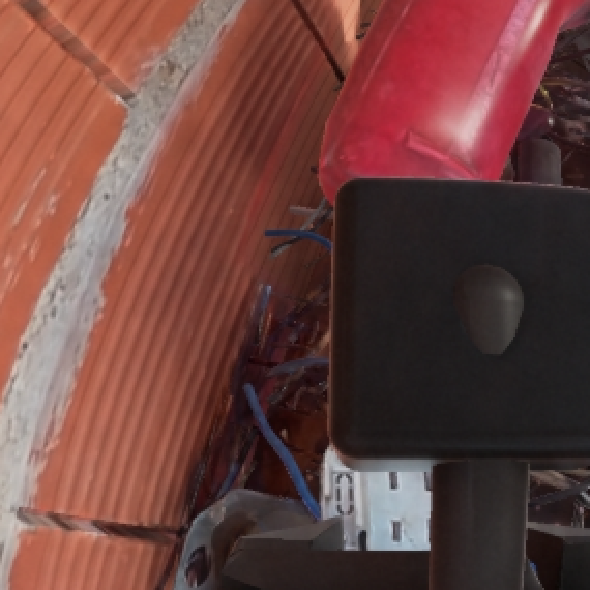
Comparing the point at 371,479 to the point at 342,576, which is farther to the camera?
the point at 371,479

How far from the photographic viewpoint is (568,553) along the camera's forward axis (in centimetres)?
10.7

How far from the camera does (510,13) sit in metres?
0.210

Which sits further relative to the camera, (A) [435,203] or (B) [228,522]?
(B) [228,522]

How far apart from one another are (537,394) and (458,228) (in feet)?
0.083

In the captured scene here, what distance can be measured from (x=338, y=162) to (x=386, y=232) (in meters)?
0.132

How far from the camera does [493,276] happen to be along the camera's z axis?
6.9 centimetres

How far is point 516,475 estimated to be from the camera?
0.213 ft

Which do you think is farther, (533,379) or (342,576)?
(342,576)

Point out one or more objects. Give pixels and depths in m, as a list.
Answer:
- red flashlight (462, 83): 0.207 m

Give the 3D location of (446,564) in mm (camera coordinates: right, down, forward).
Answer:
(20, 35, 65)

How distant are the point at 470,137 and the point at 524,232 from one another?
14.7cm

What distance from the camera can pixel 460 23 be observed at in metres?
0.208

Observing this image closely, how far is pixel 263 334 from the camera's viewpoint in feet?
1.027

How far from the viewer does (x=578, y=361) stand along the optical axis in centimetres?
6.5

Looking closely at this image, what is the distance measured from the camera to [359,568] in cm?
10.8

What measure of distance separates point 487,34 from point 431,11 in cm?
2.5

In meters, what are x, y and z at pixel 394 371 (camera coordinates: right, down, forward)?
(0.012, 0.009, 0.067)
